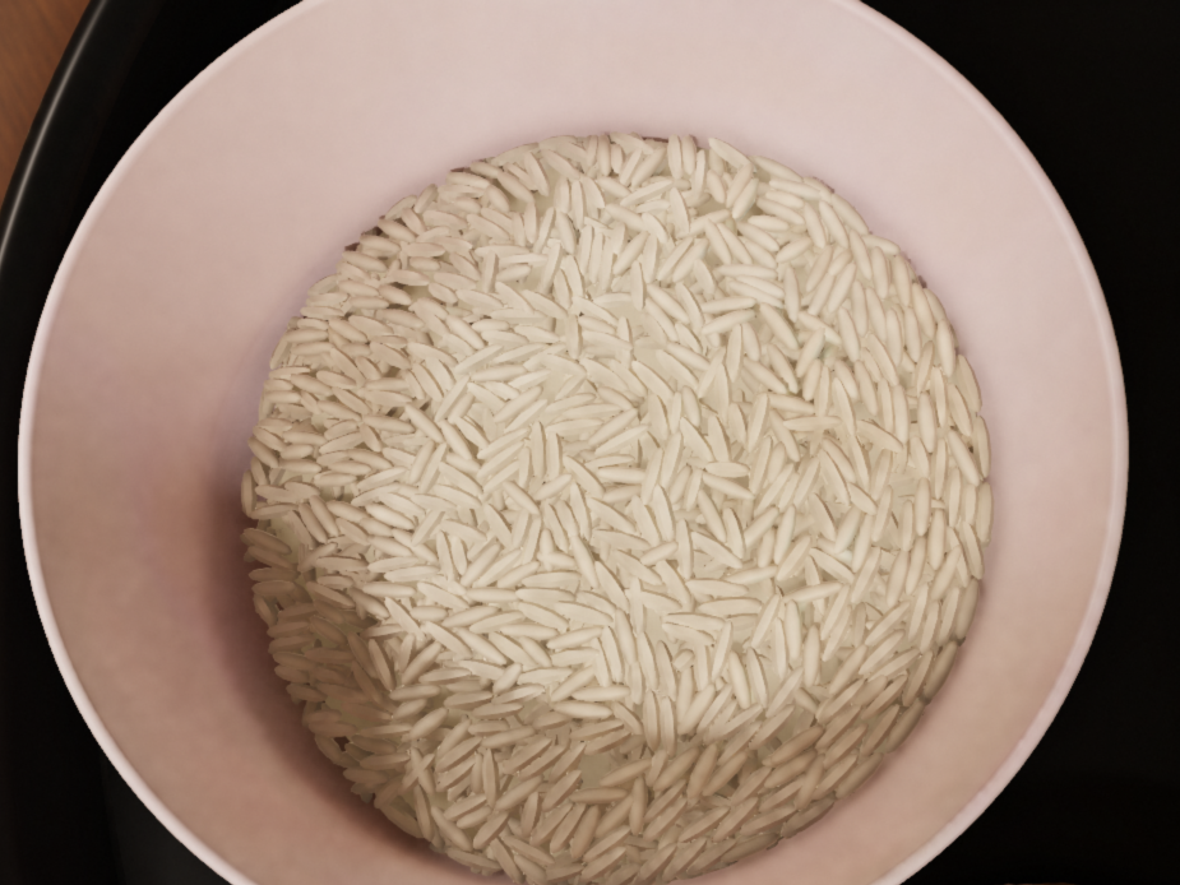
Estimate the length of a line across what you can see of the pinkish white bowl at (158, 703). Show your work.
Physical size ≈ 12.0 cm
Edge pixels: (18, 495), (1126, 495)
Size in pixels = 1126 - 18 = 1108 px
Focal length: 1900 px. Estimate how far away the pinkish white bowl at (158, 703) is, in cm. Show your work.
Depth = focal length * physical size / size in pixels = 1900 * 12.0 / 1108 = 20.6 cm
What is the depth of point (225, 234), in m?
0.24
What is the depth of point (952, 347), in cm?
22.7
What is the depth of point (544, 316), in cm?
23.9
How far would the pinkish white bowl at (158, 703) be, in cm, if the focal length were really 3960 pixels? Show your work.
Depth = focal length * physical size / size in pixels = 3960 * 12.0 / 1108 = 42.9 cm
